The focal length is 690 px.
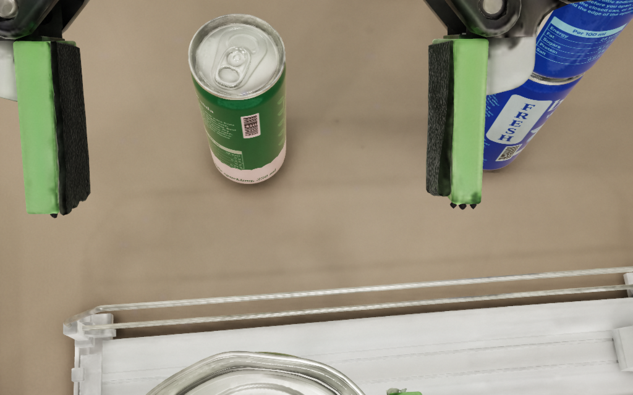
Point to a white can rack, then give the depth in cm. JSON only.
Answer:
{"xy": [440, 349], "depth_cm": 43.7}

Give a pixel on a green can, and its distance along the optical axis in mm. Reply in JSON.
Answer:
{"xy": [230, 86], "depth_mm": 358}

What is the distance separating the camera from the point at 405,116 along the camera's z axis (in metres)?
0.50

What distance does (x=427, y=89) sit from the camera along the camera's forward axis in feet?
1.67

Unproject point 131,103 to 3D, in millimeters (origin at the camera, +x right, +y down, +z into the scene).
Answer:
(-133, -67, 495)

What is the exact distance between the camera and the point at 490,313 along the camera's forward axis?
0.45 metres

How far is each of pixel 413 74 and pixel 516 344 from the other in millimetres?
207

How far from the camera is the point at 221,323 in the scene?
44.6cm

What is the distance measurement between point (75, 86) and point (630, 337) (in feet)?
1.27

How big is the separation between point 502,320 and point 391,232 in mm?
92

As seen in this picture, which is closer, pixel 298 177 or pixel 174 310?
pixel 174 310

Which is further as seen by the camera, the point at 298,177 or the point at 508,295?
the point at 298,177

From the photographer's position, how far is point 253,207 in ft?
1.55

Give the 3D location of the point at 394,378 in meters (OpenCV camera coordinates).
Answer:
(0.048, 0.113, 0.430)

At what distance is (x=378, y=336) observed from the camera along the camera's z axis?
0.44 m

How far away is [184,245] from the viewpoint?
462 mm

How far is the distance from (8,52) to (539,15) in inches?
4.45

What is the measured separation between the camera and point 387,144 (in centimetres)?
49.3

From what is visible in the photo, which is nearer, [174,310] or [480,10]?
[480,10]
